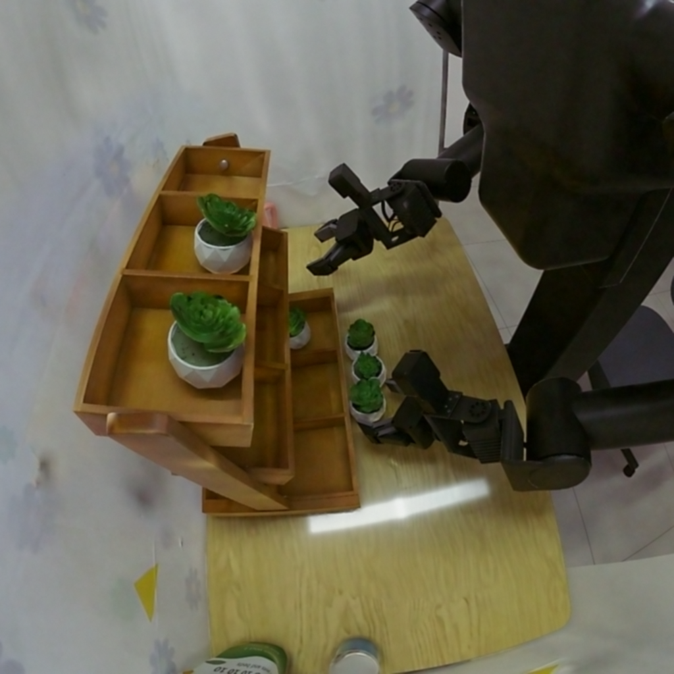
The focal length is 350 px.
hey which is further back, the surface at column 671, row 131 or the green succulent at column 230, row 251
The green succulent at column 230, row 251 sits farther back.
depth check: the surface at column 226, row 143 vs the surface at column 546, row 357, which is farther
Looks like the surface at column 546, row 357.
Quick one: the surface at column 319, row 285 nearer the lens than the surface at column 218, row 186? Return a boolean.
False
From this vantage point, how far off is the surface at column 488, row 57 (m)?
About 0.258 meters.
Does the surface at column 291, row 251 fall at a range of less than 2 meters from the camera? Return a boolean.
True
